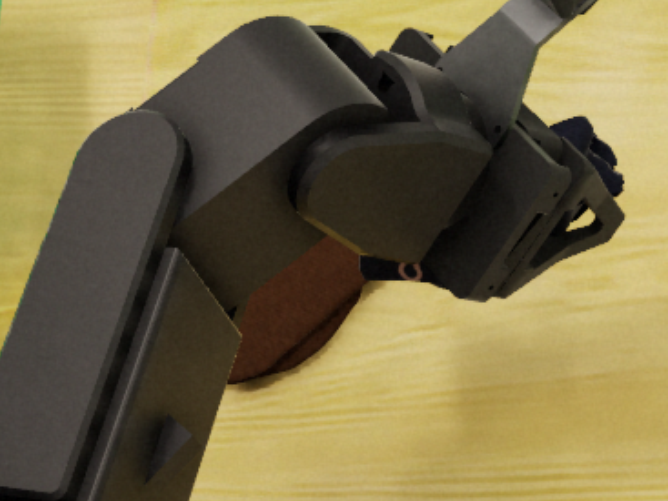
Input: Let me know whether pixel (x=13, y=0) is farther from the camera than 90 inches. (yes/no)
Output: No.
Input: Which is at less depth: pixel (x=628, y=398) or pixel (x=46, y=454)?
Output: Pixel (x=46, y=454).
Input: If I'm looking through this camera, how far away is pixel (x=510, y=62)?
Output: 32 inches.
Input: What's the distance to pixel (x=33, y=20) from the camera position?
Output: 45 inches.
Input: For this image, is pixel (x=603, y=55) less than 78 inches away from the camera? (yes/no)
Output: Yes.
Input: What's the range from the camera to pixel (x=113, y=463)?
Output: 27 inches.
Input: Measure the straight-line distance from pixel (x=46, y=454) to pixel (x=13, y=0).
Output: 21 inches.
